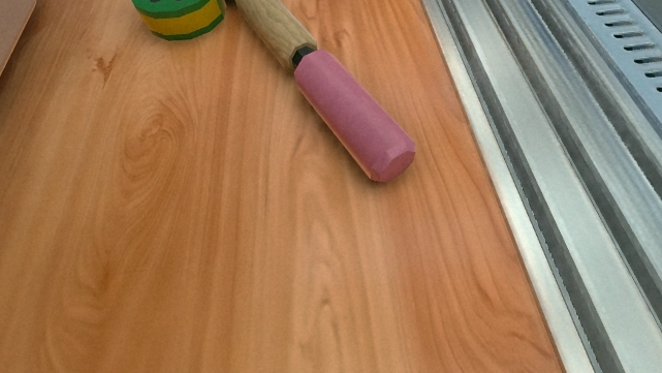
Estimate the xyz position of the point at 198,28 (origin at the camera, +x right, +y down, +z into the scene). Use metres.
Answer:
(-0.083, -0.100, 0.211)

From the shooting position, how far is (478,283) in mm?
130

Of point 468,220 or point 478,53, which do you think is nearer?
point 468,220

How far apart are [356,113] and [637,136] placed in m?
0.141

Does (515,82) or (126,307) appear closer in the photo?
(126,307)

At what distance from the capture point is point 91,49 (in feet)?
0.711

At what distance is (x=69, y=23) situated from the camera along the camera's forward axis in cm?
23.1

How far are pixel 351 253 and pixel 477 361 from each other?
0.061 meters

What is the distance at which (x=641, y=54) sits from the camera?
0.175 meters

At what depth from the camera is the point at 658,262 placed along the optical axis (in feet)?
0.409

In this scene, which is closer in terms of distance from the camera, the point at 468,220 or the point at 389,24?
the point at 468,220

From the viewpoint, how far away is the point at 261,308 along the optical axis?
13.2 cm

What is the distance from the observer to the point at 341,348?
12.3cm

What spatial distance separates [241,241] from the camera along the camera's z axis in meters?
0.146

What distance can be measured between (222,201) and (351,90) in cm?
8.0

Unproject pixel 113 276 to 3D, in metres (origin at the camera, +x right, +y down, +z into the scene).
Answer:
(-0.091, 0.038, 0.143)

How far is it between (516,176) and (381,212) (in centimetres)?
7.2
